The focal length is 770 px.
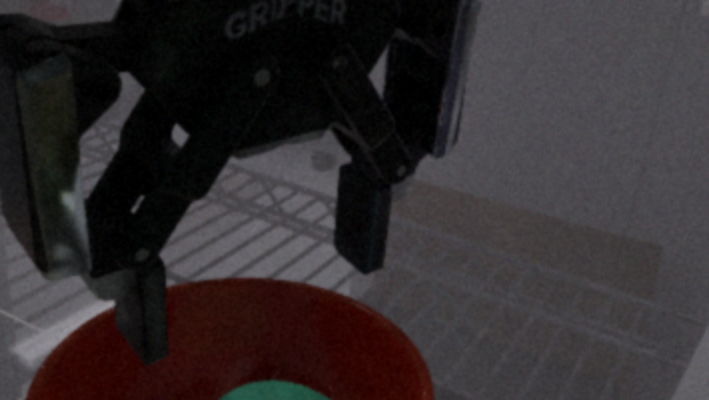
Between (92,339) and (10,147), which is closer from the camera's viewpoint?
(10,147)

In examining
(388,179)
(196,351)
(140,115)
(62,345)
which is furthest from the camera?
(196,351)

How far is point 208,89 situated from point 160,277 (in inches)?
2.24

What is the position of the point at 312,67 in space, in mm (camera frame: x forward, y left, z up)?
(219, 12, 38)

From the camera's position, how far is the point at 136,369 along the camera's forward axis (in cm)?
36.3

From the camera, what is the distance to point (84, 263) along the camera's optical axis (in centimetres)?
19.9

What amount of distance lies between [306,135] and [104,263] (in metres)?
0.067

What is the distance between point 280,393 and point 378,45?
0.467 ft

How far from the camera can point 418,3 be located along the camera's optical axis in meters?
0.241

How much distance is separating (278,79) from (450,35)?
0.062 metres

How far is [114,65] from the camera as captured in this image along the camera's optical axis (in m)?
0.190

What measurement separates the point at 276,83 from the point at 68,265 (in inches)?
2.80

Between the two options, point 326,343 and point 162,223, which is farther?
point 326,343

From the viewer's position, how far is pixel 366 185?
267 mm

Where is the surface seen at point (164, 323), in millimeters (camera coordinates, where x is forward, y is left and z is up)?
(231, 56, -36)

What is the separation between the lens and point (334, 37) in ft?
0.716

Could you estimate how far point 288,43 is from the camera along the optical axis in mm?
210

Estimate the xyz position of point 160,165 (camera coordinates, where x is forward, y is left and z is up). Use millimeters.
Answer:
(207, 51, 9)

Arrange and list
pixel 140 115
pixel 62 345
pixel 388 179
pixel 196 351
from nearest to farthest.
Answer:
pixel 140 115 → pixel 388 179 → pixel 62 345 → pixel 196 351

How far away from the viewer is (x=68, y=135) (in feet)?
0.590

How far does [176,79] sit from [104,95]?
0.73 inches

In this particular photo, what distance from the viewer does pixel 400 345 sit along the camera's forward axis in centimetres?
35.0

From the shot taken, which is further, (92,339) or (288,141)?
(92,339)
